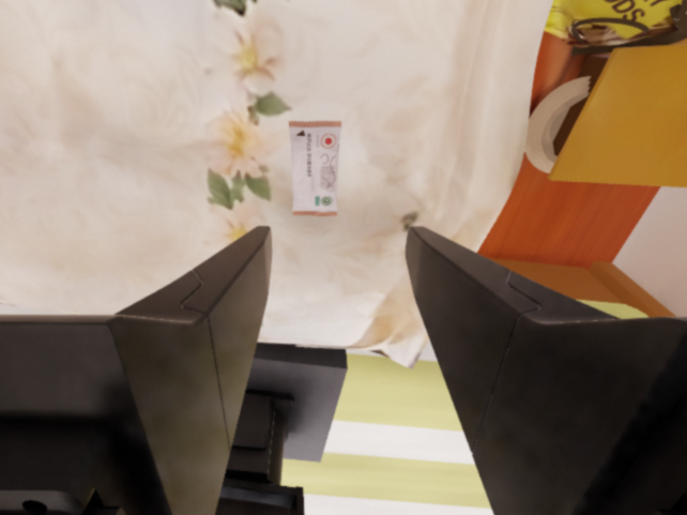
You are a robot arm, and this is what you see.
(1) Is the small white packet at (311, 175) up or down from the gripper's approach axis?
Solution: down
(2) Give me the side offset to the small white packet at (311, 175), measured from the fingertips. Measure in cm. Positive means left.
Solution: 0.8
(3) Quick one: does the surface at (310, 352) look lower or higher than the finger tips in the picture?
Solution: Lower
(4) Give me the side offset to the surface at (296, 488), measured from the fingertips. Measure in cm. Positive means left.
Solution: 1.8
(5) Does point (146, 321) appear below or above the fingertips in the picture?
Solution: Below
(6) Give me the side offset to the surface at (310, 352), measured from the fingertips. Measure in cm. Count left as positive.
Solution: 0.8
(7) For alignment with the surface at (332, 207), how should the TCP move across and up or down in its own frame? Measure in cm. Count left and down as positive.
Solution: (-0.4, 3.1)
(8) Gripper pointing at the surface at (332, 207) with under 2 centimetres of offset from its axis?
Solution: No
